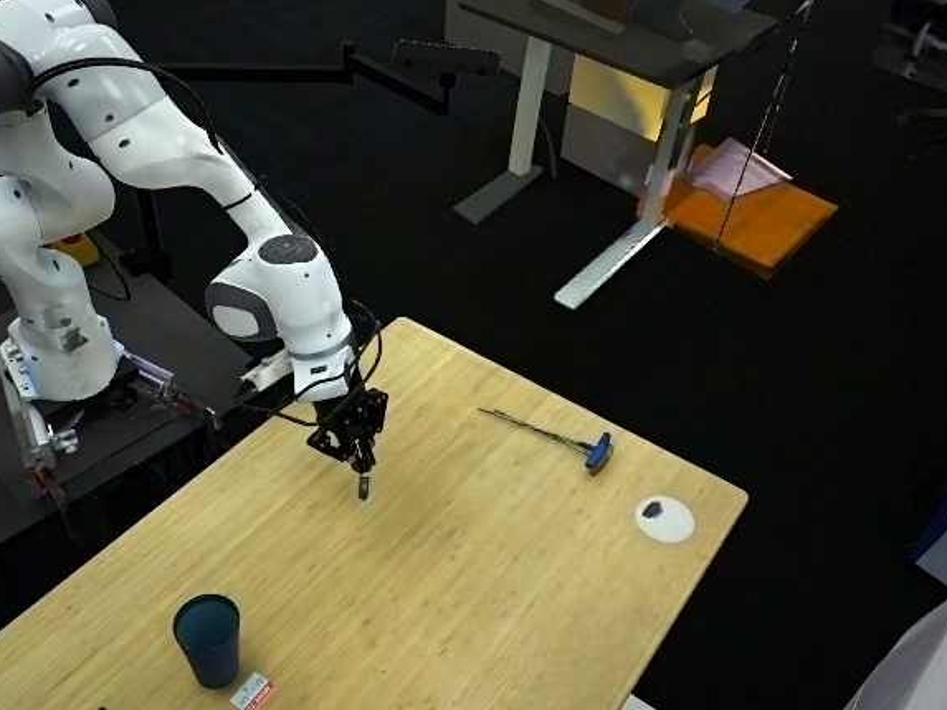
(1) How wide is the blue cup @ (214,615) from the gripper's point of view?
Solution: 7 centimeters.
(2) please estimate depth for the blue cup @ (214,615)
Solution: 123 centimeters.
